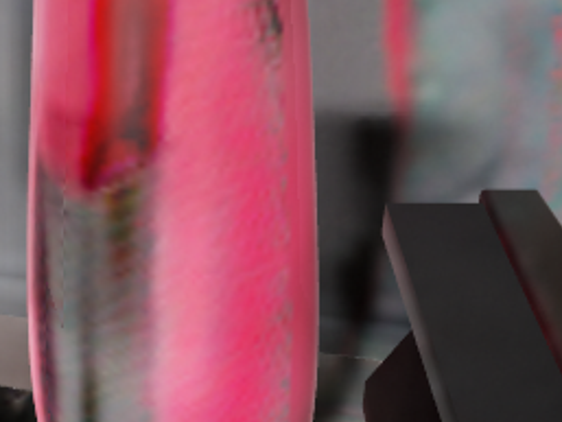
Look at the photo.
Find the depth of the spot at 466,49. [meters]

0.136 metres

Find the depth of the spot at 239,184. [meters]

0.112 metres

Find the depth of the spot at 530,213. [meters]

0.104 metres

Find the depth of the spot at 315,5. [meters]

0.133 metres

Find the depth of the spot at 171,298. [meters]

0.116 metres

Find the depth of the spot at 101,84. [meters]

0.108 metres

